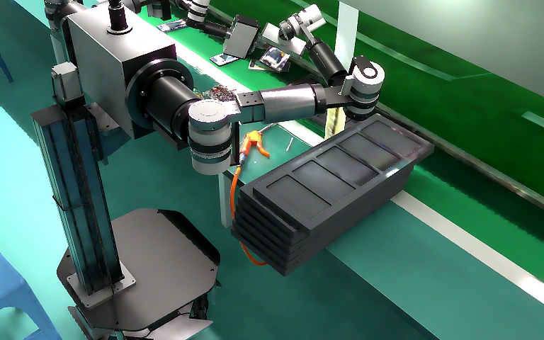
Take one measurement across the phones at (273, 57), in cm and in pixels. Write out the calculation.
Real span ≈ 7.9 cm
Endpoints: (264, 53), (284, 64)
Span in the image = √((284 − 264)² + (64 − 53)²) = 23 px
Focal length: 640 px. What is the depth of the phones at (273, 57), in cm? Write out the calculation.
Distance from the camera = focal length × real span ÷ span in the image = 640 × 7.9 ÷ 23 = 219.8 cm
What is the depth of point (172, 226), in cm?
248.9
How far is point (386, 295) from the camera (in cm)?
170.1
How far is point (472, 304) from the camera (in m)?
1.679
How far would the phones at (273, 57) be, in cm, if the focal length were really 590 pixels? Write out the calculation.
Distance from the camera = focal length × real span ÷ span in the image = 590 × 7.9 ÷ 23 = 202.7 cm
